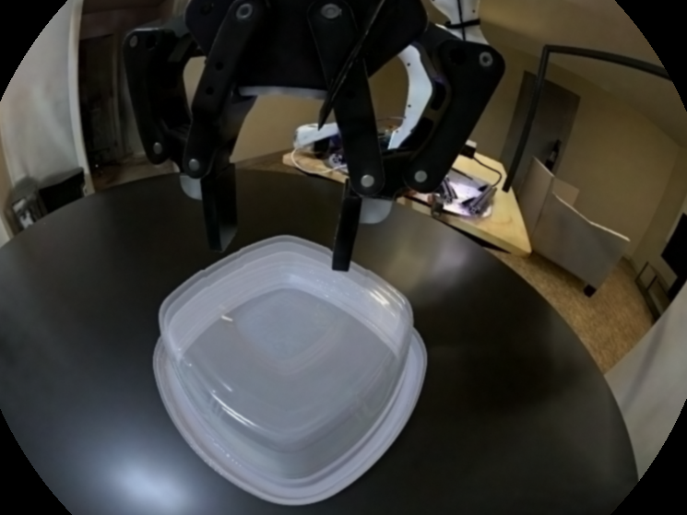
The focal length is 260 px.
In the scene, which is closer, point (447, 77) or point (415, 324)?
point (447, 77)

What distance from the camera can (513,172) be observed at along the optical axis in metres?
0.748

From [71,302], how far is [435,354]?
1.277ft

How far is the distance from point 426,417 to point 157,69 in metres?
0.255

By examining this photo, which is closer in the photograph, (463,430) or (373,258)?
(463,430)

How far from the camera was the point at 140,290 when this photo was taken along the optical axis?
0.689ft

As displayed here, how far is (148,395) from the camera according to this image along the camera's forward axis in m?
0.135

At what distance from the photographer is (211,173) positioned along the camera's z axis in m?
0.090

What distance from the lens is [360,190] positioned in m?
0.086

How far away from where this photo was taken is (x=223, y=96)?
0.064 meters

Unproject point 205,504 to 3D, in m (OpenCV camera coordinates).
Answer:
(-0.084, 0.152, 0.089)

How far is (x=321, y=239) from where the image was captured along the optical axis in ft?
1.072

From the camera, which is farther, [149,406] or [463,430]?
[463,430]

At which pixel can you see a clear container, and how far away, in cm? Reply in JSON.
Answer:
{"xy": [325, 415], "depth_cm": 9.0}

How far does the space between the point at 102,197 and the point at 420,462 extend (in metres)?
0.634

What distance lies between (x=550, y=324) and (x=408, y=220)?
0.269m

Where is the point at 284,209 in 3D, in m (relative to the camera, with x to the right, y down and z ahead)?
(-0.089, -0.072, 0.378)

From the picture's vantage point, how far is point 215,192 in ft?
0.301
